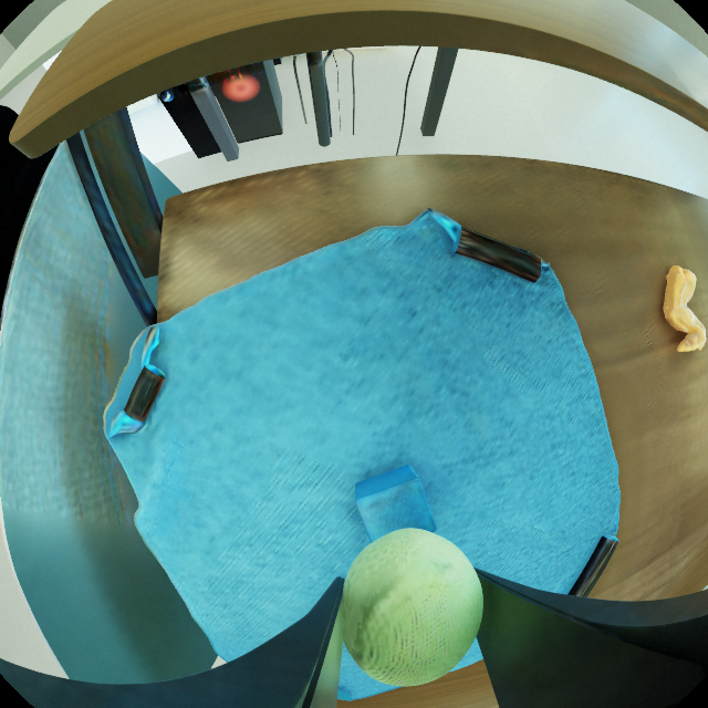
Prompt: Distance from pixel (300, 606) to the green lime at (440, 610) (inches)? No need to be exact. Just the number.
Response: 5

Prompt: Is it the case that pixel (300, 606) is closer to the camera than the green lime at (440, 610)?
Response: nope

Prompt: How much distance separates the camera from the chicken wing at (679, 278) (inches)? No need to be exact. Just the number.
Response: 6

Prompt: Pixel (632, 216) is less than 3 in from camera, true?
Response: nope

